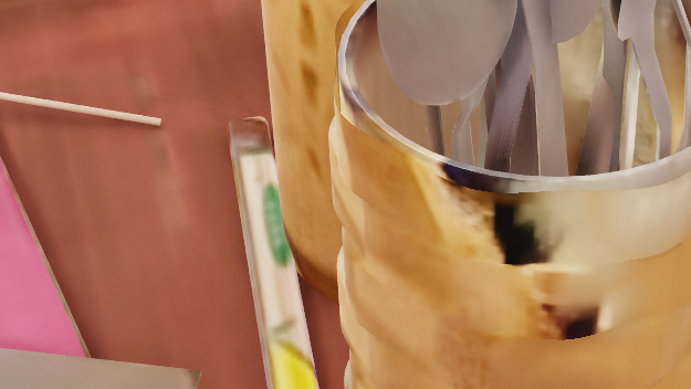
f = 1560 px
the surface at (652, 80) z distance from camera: 28.8 centimetres
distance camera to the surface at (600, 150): 36.7 centimetres
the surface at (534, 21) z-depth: 29.1 centimetres
